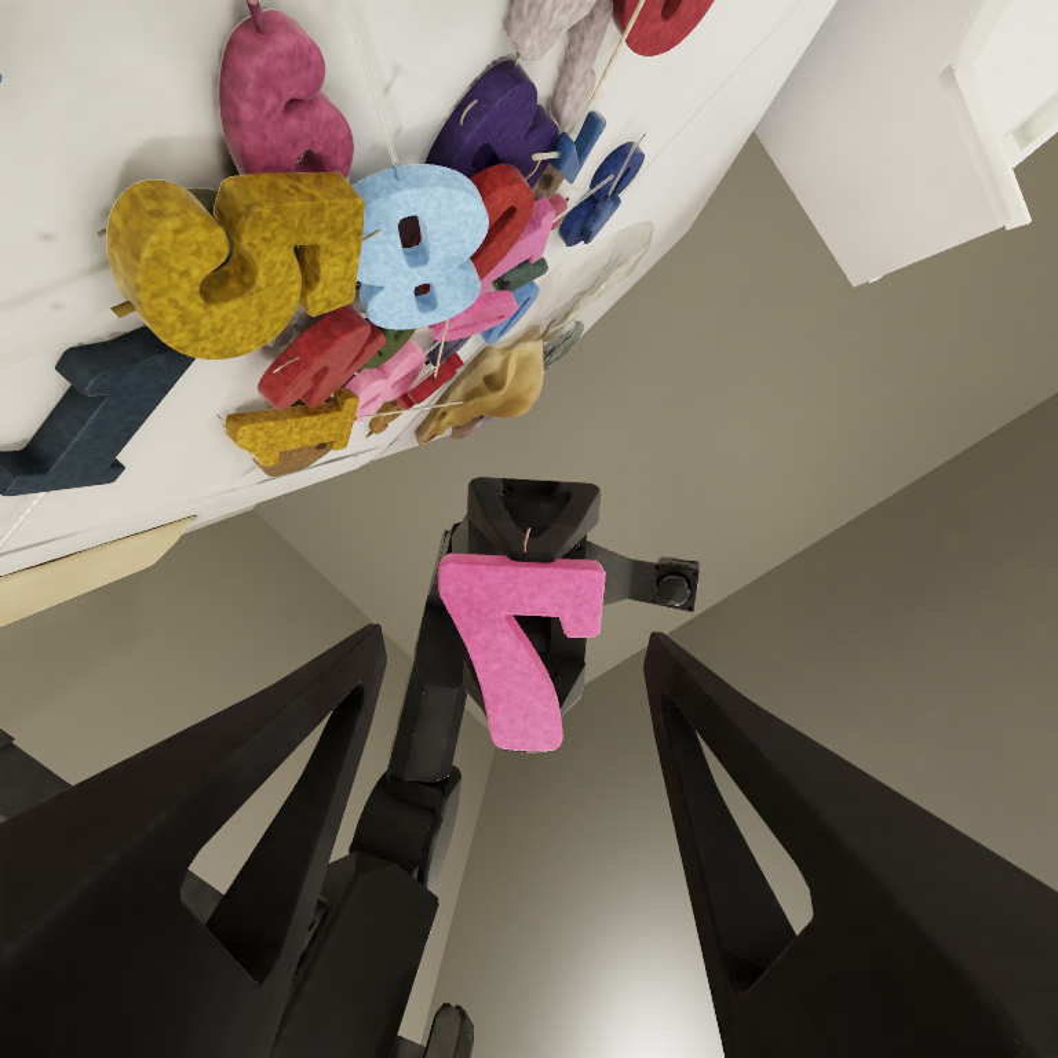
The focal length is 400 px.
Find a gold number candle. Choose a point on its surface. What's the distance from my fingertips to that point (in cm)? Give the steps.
Where the fingertips would meet: at (515, 647), depth: about 10.8 cm
Gold number candle: at (277, 210), depth: about 10.8 cm
Forward = object depth - fingertip depth = 10.8 - 10.8 = 0.0 cm
Right of the fingertips: about -6.5 cm
Down from the fingertips: about -11.8 cm
Total distance = sqrt(forward^2 + right^2 + down^2) = sqrt(0.0^2 + (-6.5)^2 + (-11.8)^2) = 13.5 cm
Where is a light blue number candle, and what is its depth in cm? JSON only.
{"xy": [456, 201], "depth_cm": 14.9}
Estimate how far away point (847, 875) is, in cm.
4.3
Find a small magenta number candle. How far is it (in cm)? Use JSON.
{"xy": [284, 81], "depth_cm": 9.7}
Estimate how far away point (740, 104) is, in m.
0.435
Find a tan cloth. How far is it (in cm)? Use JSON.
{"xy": [517, 371], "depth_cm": 53.9}
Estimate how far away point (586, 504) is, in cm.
18.2
